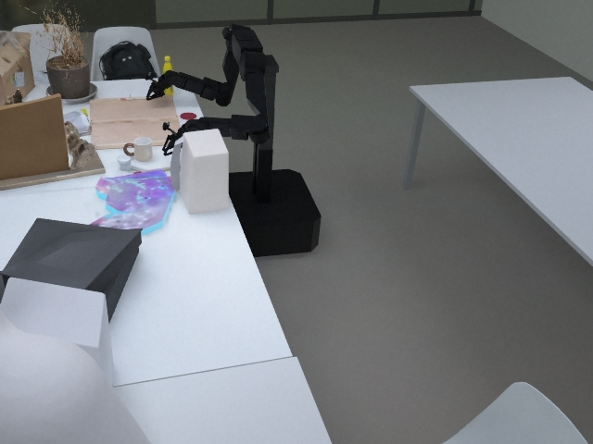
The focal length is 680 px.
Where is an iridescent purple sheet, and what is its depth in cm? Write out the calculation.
Location: (145, 202)
Opposite edges: (95, 192), (170, 205)
Size in pixels = √((170 − 95)² + (205 − 192)²) = 76 px
Actual size ≈ 34.8 cm
Distance = focal length × actual size / size in pixels = 680 × 34.8 / 76 = 311.4 cm
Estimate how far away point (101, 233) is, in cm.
250.6
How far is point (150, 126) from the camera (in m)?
3.574
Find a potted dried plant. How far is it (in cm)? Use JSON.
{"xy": [68, 80], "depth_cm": 364.9}
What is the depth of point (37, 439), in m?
1.480
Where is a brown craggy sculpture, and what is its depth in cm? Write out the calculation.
Location: (25, 138)
Opposite edges: (39, 99), (53, 182)
Size in pixels = √((53 − 39)² + (182 − 99)²) = 84 px
Actual size ≈ 38.4 cm
Distance = focal length × actual size / size in pixels = 680 × 38.4 / 84 = 310.9 cm
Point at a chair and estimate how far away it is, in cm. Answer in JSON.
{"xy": [119, 34], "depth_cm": 457.8}
